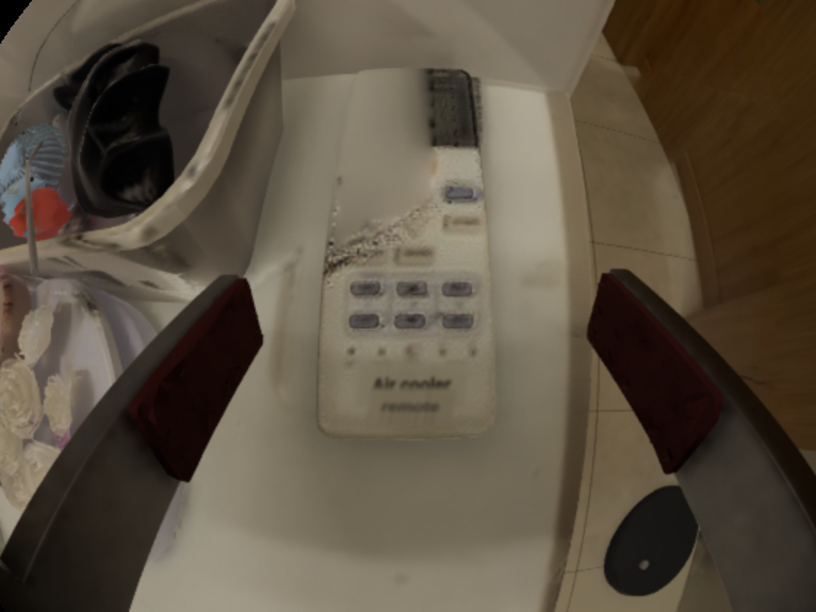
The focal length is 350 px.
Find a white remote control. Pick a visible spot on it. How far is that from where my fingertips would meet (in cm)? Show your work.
Where the fingertips would meet: at (425, 306), depth ≈ 7.1 cm
White remote control: at (402, 258), depth ≈ 11.0 cm
Forward = object depth − fingertip depth = 11.0 − 7.1 = 3.9 cm
Right of the fingertips ≈ -0.7 cm
Down from the fingertips ≈ -1.8 cm
Distance = √(forward² + right² + down²) = √(3.9² + (-0.7)² + (-1.8)²) = 4.4 cm
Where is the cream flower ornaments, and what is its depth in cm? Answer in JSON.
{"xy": [57, 403], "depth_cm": 7.4}
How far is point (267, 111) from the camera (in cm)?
10.9
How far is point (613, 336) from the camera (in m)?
0.062
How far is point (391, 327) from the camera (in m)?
0.107
